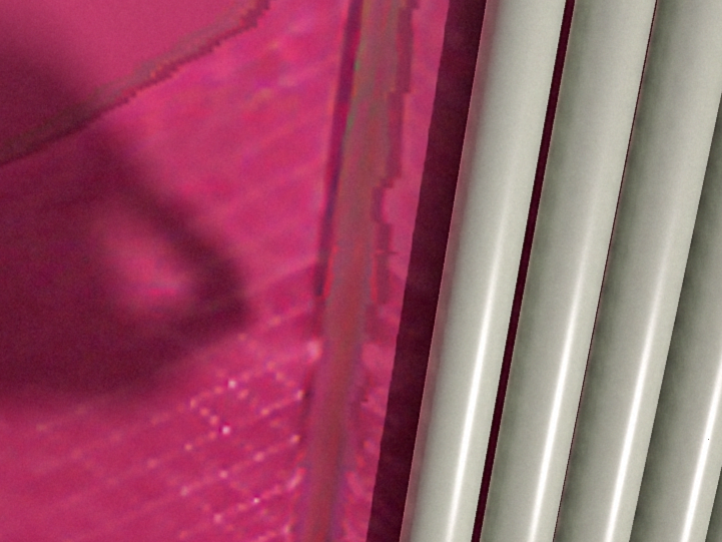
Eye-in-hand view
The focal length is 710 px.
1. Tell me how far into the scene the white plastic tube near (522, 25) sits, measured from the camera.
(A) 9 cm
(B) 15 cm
B
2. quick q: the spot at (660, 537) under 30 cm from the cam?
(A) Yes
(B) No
A
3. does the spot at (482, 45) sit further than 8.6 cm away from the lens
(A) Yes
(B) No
A
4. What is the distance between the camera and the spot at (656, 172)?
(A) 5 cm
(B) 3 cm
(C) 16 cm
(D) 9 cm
C
